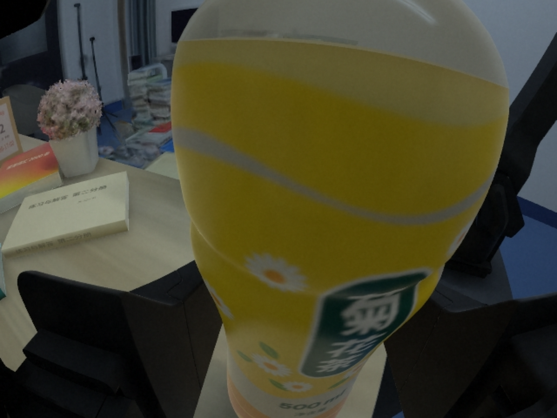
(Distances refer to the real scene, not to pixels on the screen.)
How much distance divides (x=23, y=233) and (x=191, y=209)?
1.241 ft

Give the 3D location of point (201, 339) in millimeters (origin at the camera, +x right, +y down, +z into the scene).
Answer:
(-22, 37, 72)

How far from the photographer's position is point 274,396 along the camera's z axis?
0.260 ft

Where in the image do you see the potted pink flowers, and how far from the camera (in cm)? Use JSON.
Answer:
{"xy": [68, 112], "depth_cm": 32.8}

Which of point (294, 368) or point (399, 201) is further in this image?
point (294, 368)

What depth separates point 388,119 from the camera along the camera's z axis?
0.078ft

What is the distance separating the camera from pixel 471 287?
257 millimetres

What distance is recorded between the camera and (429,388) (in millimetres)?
58

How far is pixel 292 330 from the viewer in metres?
0.04

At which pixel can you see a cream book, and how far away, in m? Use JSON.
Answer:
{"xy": [57, 223], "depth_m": 0.280}

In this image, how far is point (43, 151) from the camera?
44.4 centimetres

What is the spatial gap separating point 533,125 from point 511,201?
76mm

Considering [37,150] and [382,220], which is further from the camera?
[37,150]

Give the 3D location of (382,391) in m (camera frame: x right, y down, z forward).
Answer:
(0.185, 0.324, 0.407)

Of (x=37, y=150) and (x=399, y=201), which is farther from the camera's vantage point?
(x=37, y=150)

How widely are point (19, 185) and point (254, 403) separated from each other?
1.646 ft

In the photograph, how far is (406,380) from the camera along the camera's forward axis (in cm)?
7.0

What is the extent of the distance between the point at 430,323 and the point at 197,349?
64 millimetres

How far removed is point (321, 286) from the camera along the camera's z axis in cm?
3.7
